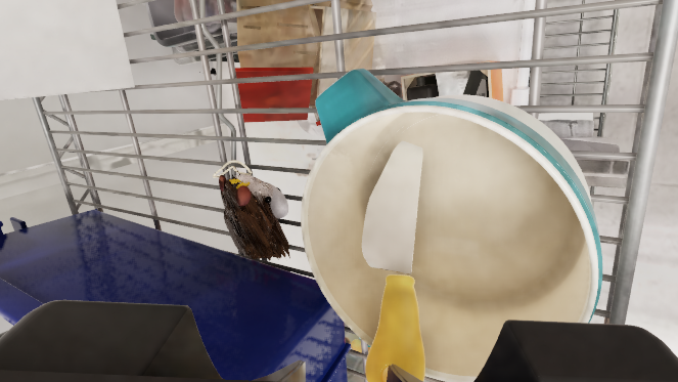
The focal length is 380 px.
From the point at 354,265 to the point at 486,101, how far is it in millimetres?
111

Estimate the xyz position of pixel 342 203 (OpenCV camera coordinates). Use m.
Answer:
(0.002, 0.007, 0.212)

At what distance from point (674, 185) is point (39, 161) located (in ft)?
4.49

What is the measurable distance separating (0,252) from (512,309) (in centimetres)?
39.0

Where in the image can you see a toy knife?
(390, 240)

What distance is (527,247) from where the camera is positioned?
18.8cm

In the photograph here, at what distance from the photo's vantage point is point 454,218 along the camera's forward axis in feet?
0.67

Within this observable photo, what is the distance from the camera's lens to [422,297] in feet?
0.73

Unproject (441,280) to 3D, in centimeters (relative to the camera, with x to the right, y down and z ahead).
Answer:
(6.0, 5.2, 22.2)

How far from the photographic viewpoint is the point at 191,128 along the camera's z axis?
1248 mm

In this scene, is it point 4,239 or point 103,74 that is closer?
point 103,74

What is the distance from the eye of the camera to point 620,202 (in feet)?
0.53

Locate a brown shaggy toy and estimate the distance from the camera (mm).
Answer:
(258, 229), 249 mm

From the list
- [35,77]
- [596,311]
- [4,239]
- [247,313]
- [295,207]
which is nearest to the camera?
[596,311]

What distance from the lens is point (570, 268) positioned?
0.17 metres

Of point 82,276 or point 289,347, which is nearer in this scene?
point 289,347

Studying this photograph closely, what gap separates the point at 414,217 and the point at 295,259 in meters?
1.24

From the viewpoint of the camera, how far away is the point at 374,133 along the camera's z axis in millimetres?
197

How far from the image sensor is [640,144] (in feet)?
0.49
